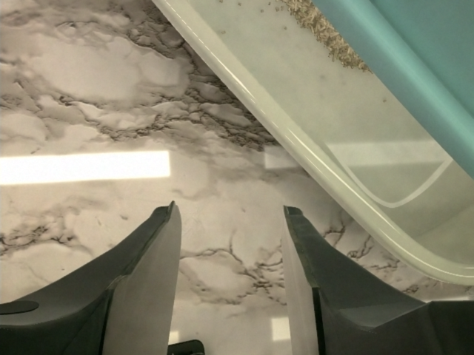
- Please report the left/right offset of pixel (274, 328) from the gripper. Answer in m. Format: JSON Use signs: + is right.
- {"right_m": 0.031}
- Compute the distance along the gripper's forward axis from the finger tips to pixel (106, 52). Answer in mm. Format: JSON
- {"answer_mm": 207}
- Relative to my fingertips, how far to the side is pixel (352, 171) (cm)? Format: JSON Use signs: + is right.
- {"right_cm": 9.5}
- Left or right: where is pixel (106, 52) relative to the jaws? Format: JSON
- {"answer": "left"}
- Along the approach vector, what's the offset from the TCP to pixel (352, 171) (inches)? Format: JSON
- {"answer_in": 6.1}
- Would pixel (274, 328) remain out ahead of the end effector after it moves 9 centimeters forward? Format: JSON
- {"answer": false}
